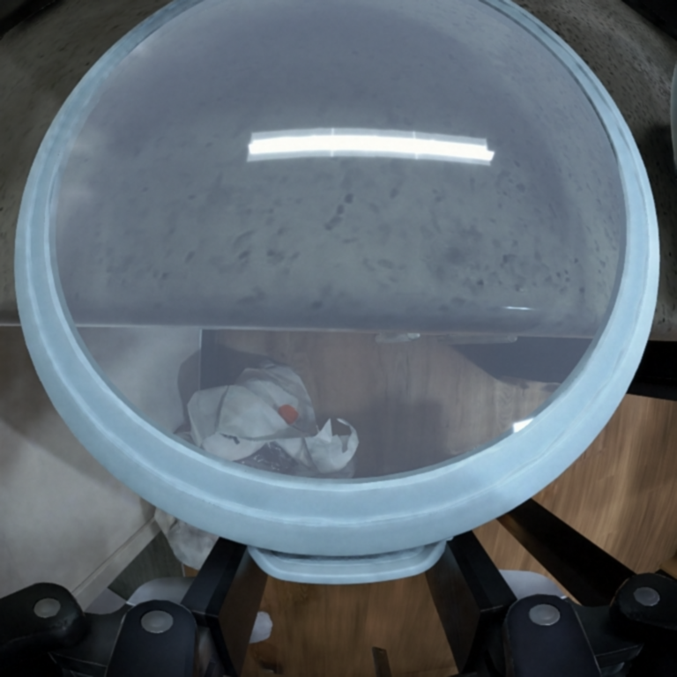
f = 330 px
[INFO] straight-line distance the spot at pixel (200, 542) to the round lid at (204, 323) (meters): 0.730
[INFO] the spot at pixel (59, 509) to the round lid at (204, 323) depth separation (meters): 0.226
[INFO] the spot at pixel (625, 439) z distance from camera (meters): 0.961
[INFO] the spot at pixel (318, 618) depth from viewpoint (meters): 0.927
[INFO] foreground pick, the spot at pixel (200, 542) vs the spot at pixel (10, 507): spot at pixel (10, 507)
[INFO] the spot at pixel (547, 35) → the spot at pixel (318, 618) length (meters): 1.450
